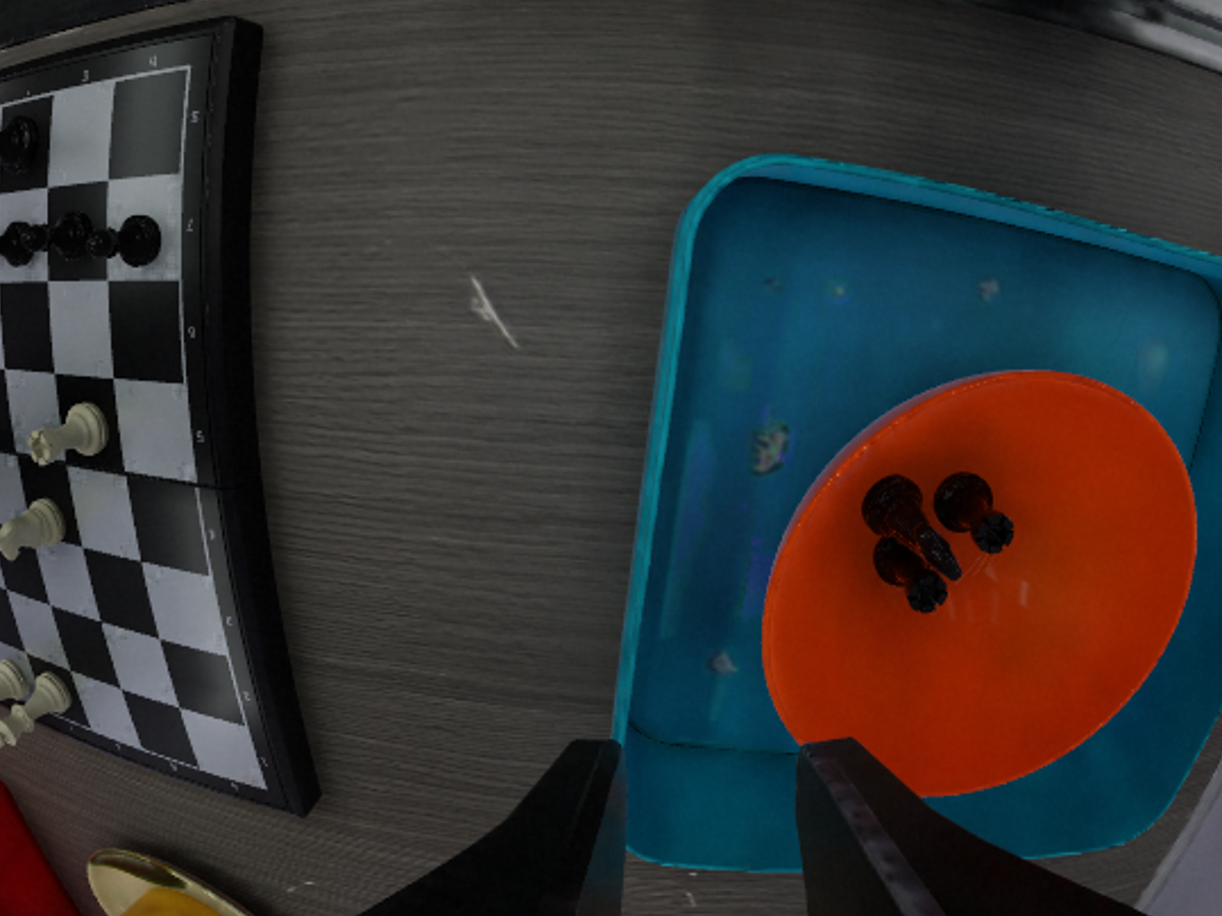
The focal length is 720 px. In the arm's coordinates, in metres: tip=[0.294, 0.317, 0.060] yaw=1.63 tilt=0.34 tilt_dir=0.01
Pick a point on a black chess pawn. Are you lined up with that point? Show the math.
Black chess pawn: pixel (69, 230)
Going straight down, the gripper lands at: (693, 500)
Offset right in the image ~ -0.193 m
Offset up in the image ~ 0.086 m
Image right, in the arm's axes = (cos(yaw), sin(yaw)) = (cos(1.63), sin(1.63)) = (-0.059, 0.998)
Image up, in the arm's axes = (-sin(yaw), cos(yaw)) = (-0.998, -0.059)
Move = offset right * image right + offset up * image up = -0.193 * (-0.059, 0.998) + 0.086 * (-0.998, -0.059) = (-0.074, -0.198) m
Target = tip + move = (0.294, 0.317) + (-0.074, -0.198) = (0.220, 0.119) m
Length of the move = sqrt((-0.074)**2 + (-0.198)**2) = 0.211 m
Lined up (within 0.02 m)? 0.211 >= 0.02, so no
